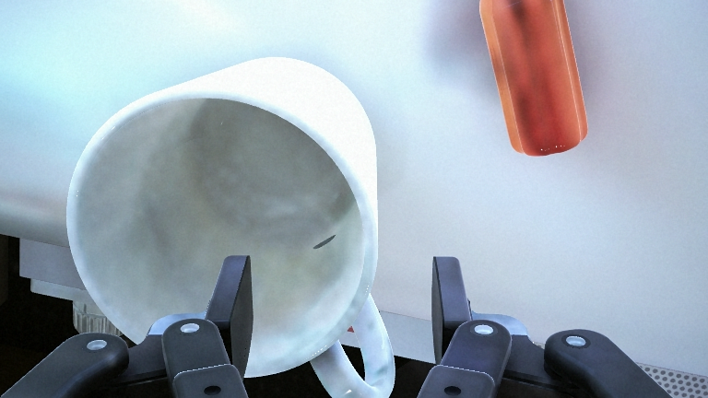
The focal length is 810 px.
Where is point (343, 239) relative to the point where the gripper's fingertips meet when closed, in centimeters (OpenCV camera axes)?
(-0.1, -0.8, 8.6)

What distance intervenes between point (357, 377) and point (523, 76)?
12.1 centimetres

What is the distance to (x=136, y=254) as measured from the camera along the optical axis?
0.281 m

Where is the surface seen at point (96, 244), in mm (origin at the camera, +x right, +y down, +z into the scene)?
(-83, 15, 261)

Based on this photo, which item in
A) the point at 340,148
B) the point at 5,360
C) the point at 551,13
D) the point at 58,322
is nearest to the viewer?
the point at 340,148

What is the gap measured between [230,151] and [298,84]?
8.2cm

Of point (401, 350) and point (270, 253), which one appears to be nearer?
point (270, 253)

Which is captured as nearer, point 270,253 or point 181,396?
point 181,396

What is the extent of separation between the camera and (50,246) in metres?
0.552

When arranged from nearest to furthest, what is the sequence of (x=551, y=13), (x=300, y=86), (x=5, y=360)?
1. (x=300, y=86)
2. (x=551, y=13)
3. (x=5, y=360)

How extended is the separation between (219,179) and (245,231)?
25 millimetres

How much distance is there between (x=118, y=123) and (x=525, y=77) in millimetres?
143

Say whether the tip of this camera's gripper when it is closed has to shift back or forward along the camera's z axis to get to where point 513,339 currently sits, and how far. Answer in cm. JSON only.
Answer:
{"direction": "back", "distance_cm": 4.3}

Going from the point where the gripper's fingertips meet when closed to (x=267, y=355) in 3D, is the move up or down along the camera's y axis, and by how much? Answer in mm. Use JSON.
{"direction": "down", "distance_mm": 27}

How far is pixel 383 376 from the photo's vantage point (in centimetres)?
29.1

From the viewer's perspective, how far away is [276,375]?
1.289 m

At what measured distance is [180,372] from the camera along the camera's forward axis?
0.150 metres

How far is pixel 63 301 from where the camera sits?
4.227 feet

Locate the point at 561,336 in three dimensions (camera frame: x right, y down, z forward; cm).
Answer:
(4.3, 2.9, 16.8)

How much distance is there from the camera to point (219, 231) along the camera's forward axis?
327 mm

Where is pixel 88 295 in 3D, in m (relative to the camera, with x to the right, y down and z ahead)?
(-0.186, 0.067, 0.566)

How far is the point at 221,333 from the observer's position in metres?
0.180

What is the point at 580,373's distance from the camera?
157mm

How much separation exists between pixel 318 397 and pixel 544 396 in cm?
116.8

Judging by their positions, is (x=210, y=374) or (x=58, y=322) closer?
(x=210, y=374)

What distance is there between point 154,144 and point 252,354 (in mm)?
83

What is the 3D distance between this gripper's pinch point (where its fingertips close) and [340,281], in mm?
56
